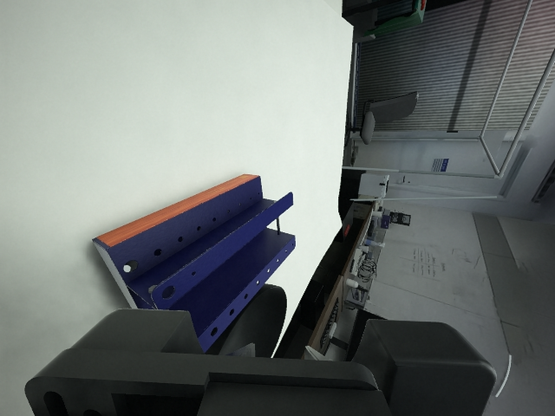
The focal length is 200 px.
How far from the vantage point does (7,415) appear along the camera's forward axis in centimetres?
14.3

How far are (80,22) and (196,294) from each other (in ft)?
0.77

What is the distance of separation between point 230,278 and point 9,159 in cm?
18.7

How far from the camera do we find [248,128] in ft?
0.95

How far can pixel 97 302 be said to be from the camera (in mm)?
175

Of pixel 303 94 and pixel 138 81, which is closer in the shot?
pixel 138 81

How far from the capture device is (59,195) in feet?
0.47

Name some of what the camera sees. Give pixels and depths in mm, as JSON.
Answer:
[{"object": "blue block", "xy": [223, 253], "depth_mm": 177}]

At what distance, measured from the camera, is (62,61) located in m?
0.13

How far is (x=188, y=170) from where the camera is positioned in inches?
8.84

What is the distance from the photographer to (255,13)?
0.26 m

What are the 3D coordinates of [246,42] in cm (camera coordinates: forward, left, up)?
(26.0, 4.0, 21.2)

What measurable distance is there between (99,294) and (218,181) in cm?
15.9

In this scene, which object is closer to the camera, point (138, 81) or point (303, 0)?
point (138, 81)

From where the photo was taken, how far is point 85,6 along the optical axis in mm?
138

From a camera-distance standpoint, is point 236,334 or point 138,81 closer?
point 138,81

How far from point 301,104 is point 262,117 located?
0.13 meters

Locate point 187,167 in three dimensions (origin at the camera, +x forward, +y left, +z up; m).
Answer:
(0.223, 0.099, 0.044)
